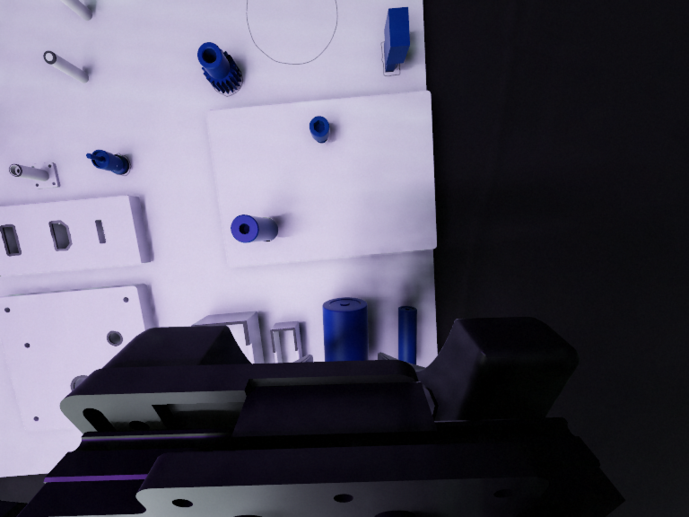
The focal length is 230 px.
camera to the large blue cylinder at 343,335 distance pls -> The camera is 15.1 cm from the large blue cylinder at 343,335.
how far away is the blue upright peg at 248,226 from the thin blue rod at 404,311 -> About 12.1 cm.
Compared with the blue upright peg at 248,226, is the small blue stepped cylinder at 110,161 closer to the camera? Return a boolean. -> False
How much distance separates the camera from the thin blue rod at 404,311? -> Estimated at 17.0 cm.
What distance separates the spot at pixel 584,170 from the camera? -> Looks like 17.7 cm.
